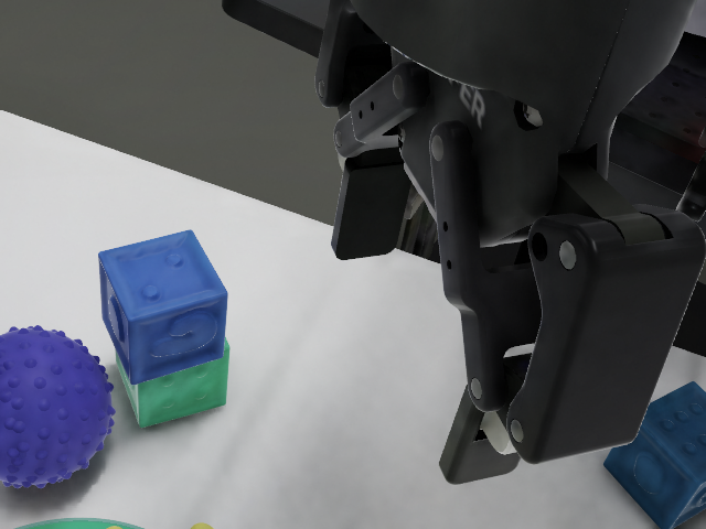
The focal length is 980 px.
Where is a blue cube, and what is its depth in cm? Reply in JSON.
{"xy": [168, 309], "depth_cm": 50.2}
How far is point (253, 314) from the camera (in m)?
0.651
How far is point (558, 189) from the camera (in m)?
0.205
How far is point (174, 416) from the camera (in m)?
0.580
